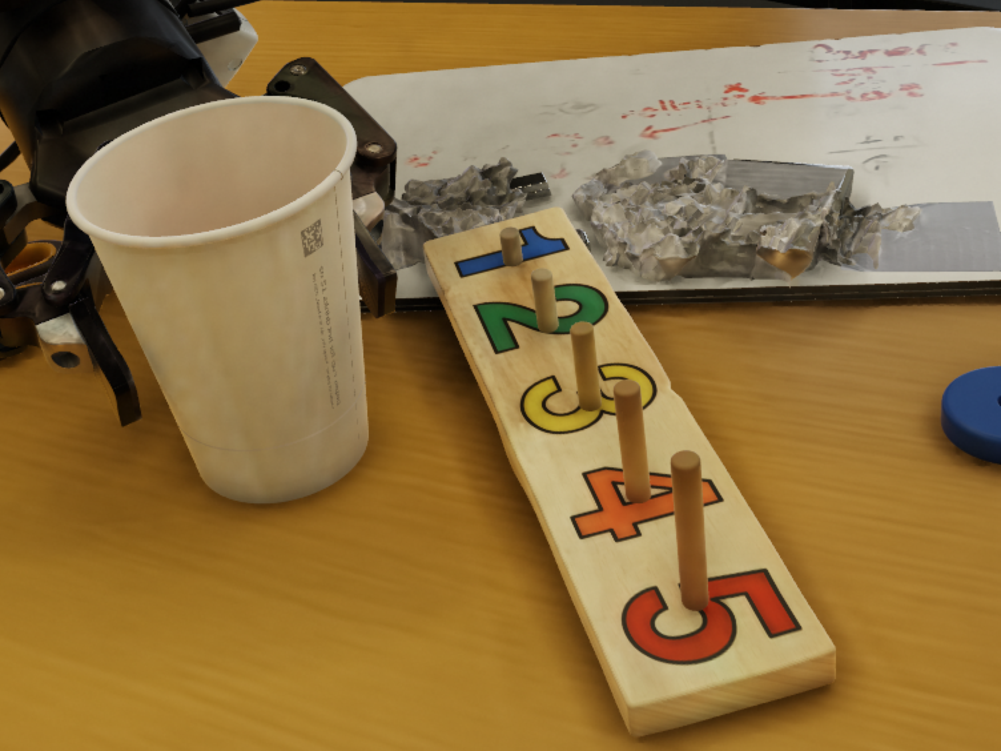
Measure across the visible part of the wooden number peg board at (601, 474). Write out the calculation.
Physical size ~ 5.5 cm
Edge pixels: (532, 505), (701, 430)
Size in the image = sqrt((701 - 532)**2 + (505 - 430)**2) = 185 px
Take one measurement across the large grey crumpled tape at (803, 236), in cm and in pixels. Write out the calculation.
Physical size ~ 11.1 cm
Edge pixels: (577, 208), (881, 238)
Size in the image = sqrt((881 - 577)**2 + (238 - 208)**2) = 305 px
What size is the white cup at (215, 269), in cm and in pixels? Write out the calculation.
Physical size ~ 12.7 cm
Edge pixels: (208, 102), (225, 496)
Size in the image = sqrt((225 - 208)**2 + (496 - 102)**2) = 394 px
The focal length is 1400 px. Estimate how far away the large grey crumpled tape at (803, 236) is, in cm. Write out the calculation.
Depth = focal length * physical size / size in the image = 1400 * 11.1 / 305 = 51.0 cm
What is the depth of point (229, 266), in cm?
38.8
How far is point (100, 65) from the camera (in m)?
0.479
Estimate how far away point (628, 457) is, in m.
0.380
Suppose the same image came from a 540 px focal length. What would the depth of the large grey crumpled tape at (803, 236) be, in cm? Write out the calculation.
Depth = focal length * physical size / size in the image = 540 * 11.1 / 305 = 19.7 cm
